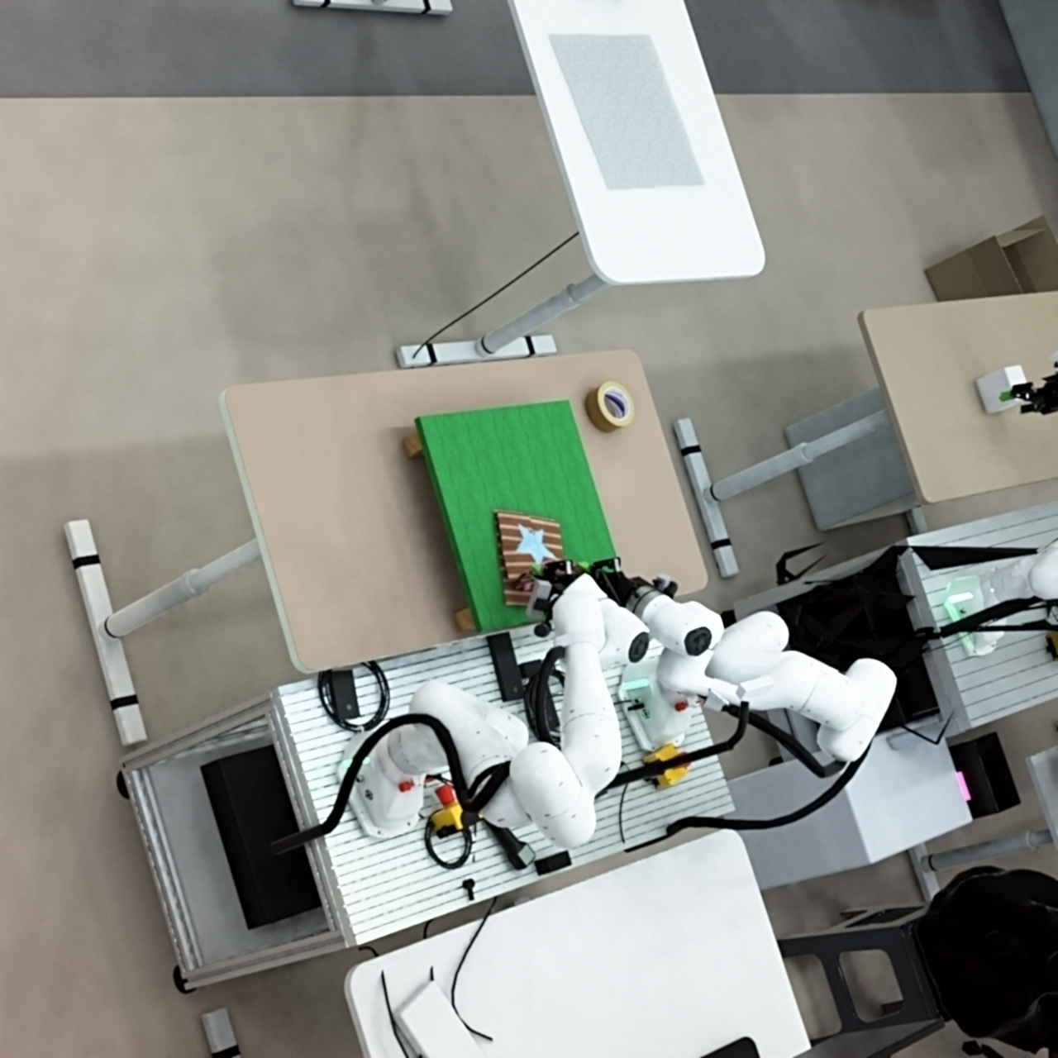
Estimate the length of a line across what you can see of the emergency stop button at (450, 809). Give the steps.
Actual span ~ 10.7 cm
Endpoints: (439, 786), (461, 830)
Span in the image = sqrt((461 - 439)**2 + (830 - 786)**2) = 49 px
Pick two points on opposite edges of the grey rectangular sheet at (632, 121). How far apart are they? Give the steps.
Actual span ~ 42.2 cm
Endpoints: (599, 34), (657, 186)
Span in the image = sqrt((657 - 599)**2 + (186 - 34)**2) = 163 px
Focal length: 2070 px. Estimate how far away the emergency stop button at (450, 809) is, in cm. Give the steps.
Distance = focal length * actual span / span in the image = 2070 * 10.7 / 49 = 452.0 cm
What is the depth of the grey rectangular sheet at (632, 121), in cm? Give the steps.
Distance = focal length * actual span / span in the image = 2070 * 42.2 / 163 = 535.9 cm
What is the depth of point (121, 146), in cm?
533.0
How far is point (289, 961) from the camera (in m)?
4.307
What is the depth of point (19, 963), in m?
4.501
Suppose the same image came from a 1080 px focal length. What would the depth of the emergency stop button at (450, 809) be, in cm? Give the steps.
Distance = focal length * actual span / span in the image = 1080 * 10.7 / 49 = 235.8 cm
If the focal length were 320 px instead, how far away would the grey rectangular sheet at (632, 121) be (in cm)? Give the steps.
Distance = focal length * actual span / span in the image = 320 * 42.2 / 163 = 82.8 cm
